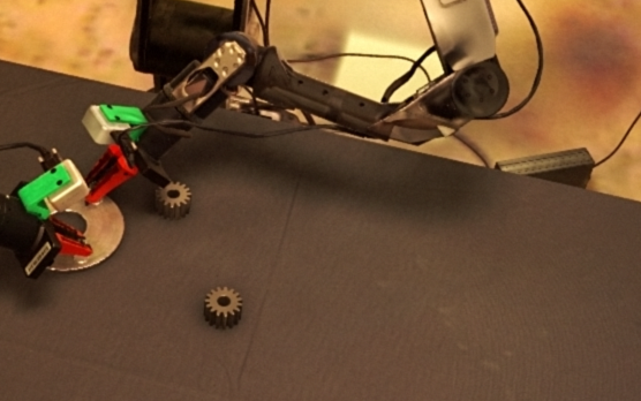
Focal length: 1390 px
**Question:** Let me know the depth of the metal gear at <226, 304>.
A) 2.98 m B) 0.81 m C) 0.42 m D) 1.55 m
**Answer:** D

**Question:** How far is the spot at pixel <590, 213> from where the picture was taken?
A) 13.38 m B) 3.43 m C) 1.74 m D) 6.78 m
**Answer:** C

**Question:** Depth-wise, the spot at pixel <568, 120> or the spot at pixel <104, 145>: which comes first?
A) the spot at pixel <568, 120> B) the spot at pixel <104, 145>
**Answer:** B

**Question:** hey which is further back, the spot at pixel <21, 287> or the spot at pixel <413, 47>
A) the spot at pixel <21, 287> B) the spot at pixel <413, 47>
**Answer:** B

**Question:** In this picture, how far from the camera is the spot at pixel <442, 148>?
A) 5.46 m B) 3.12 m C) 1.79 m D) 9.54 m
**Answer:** B

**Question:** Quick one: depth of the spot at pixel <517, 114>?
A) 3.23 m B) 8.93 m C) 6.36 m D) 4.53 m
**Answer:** A

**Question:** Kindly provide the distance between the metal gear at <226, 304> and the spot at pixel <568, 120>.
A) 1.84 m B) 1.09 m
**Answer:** A

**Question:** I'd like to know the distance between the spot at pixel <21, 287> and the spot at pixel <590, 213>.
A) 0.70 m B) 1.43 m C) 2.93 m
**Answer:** A

